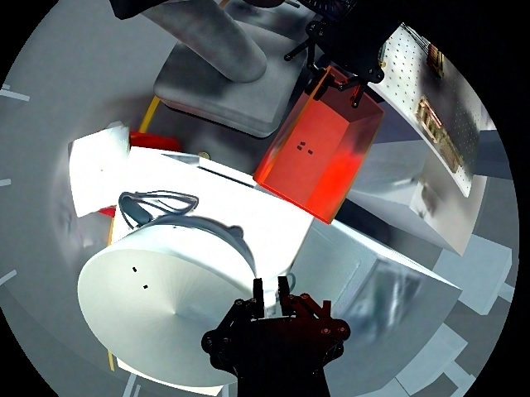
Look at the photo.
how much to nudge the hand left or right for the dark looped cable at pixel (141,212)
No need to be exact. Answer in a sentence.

Laterally, the dark looped cable at pixel (141,212) lies away from the gripper tips by 20 cm to the left.

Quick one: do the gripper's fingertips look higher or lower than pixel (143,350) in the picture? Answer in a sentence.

In the picture, the gripper's fingertips appear higher than pixel (143,350).

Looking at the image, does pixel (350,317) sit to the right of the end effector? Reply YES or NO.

YES.

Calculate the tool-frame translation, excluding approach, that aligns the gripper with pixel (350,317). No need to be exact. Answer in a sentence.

Aligning the claw with pixel (350,317) in the gripper frame takes 18 cm to the right and 22 cm down.

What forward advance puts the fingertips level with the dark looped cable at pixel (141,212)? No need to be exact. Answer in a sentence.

Along the tool axis, the dark looped cable at pixel (141,212) sits beyond the tool tip by 14 cm.

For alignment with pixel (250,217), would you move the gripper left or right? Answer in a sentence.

With respect to the fingers, pixel (250,217) is located on the left.

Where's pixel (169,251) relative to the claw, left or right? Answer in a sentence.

Measured against the claw, pixel (169,251) lies left.

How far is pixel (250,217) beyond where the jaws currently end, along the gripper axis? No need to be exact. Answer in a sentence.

Pixel (250,217) lies ahead of the gripper tips, along the gripper axis, by 17 cm.

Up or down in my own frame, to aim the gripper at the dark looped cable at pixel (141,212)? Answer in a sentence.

In the tool frame, pointing straight at the dark looped cable at pixel (141,212) requires the gripper to move up.

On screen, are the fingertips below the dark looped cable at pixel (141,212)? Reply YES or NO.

YES.

